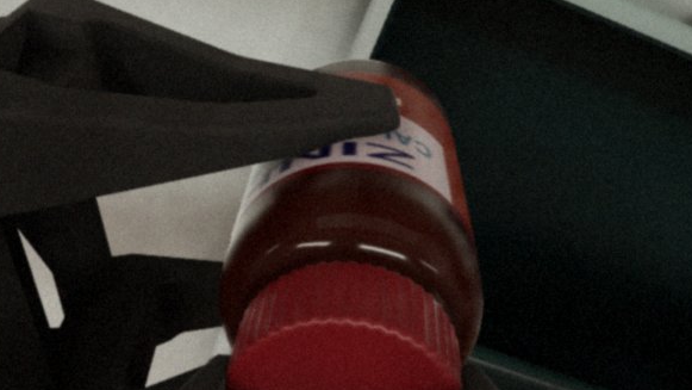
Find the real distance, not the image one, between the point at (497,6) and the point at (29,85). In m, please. Roughly 0.187 m.
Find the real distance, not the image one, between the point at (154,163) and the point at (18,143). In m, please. Roughly 0.021 m.
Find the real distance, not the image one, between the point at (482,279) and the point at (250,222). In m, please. Roughly 0.215 m.
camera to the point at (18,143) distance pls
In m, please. Roughly 0.111 m.
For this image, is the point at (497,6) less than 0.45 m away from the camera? Yes.
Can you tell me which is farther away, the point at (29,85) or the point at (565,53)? The point at (565,53).
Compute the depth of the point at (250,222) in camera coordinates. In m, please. Roughly 0.123 m.
